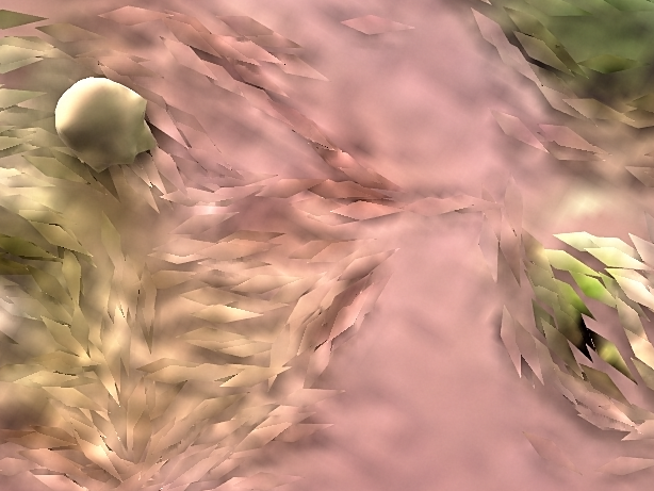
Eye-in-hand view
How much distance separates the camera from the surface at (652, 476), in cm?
14.1 centimeters.
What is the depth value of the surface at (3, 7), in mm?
128 millimeters.
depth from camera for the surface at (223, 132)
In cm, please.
13.2 centimeters.
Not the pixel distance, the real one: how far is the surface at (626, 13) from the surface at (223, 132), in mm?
55 millimeters.
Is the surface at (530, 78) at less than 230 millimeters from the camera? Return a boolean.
True
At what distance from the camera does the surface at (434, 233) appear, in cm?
13.5 centimeters.
